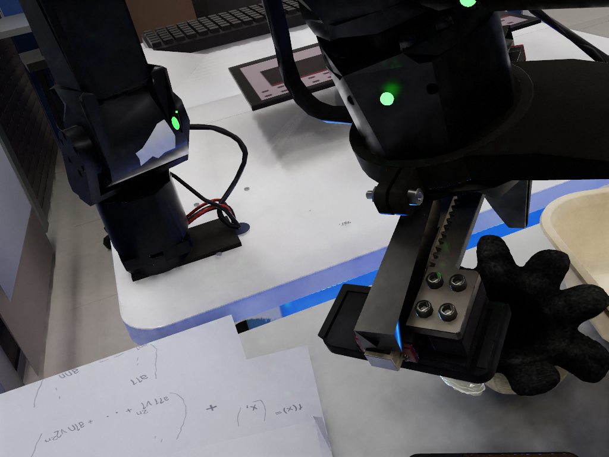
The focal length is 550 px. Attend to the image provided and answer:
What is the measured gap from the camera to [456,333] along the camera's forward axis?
0.156 m

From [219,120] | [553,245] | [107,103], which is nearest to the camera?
[553,245]

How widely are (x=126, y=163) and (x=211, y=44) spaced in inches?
22.94

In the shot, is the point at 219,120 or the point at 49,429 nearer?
the point at 49,429

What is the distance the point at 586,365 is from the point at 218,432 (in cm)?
18.4

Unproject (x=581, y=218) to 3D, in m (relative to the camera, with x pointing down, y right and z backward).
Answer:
(-0.007, 0.175, -0.346)

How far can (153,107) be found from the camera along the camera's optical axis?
35.9 centimetres

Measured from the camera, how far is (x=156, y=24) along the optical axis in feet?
4.787

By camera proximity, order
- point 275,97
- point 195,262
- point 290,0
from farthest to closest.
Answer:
point 290,0
point 275,97
point 195,262

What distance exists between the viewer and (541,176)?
0.164 metres

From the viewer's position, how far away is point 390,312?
0.531ft

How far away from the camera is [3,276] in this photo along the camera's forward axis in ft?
3.850

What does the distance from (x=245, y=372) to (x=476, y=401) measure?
13.2 centimetres

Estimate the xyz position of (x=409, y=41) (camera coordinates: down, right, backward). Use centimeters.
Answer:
(-5.1, 2.9, -15.0)

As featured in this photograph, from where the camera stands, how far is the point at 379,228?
43.8cm

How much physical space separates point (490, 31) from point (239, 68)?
1.730 ft

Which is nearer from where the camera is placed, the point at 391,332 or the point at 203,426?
the point at 391,332

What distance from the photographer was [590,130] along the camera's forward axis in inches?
6.31

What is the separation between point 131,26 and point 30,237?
1.673 meters

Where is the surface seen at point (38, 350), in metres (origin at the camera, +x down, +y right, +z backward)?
(0.340, -0.738, -1.522)

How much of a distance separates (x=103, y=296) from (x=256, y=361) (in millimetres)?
1563

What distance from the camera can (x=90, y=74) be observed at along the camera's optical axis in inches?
12.95

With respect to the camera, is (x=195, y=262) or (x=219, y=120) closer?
(x=195, y=262)
